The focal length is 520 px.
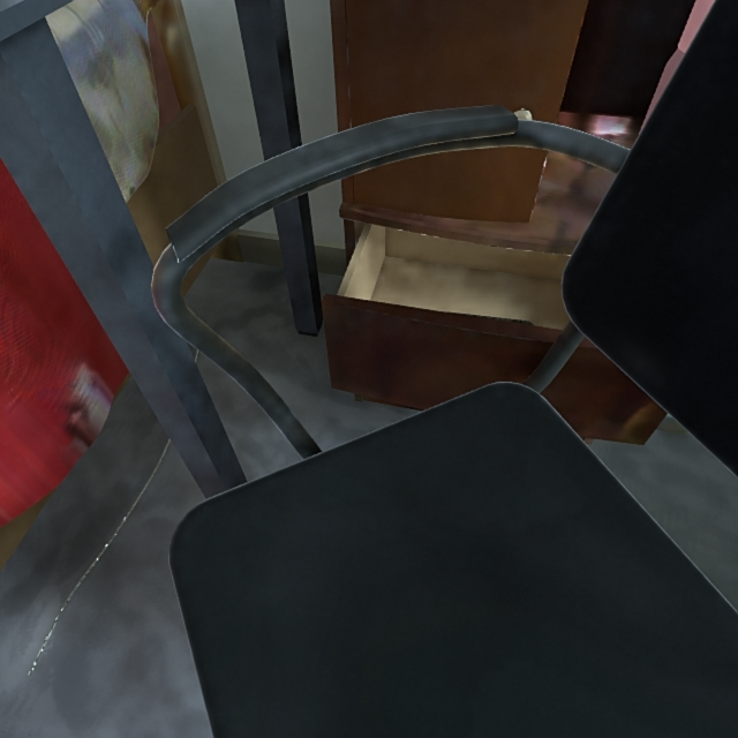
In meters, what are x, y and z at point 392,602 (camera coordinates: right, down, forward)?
(0.019, 0.188, 0.418)

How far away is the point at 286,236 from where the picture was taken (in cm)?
98.1

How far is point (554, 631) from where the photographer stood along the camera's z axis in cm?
40.7

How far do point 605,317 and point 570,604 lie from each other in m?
0.245

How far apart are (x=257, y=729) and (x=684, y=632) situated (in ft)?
1.081

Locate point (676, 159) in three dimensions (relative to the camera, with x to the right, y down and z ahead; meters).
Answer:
(0.223, -0.152, 0.377)

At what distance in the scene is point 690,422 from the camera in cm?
41.5

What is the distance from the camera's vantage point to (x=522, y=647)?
400 millimetres

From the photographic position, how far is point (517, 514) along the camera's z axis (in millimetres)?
470

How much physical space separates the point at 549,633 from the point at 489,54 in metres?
0.538

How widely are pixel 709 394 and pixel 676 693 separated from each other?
22.1 centimetres

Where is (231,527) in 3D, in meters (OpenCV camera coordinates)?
(-0.119, 0.137, 0.449)

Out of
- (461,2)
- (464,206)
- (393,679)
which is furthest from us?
(464,206)

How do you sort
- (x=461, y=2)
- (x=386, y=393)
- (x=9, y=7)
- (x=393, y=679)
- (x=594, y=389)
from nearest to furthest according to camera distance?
(x=9, y=7)
(x=393, y=679)
(x=461, y=2)
(x=594, y=389)
(x=386, y=393)

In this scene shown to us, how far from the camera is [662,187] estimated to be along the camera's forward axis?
0.391m

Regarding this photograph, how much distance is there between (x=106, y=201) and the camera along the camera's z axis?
0.448m

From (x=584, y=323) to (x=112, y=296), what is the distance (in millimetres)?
450

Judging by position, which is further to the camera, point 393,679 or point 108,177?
point 108,177

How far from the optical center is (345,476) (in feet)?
1.590

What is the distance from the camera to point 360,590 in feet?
1.385

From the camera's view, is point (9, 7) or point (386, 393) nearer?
point (9, 7)

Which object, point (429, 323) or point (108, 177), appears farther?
point (429, 323)

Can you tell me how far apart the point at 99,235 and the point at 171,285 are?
126mm
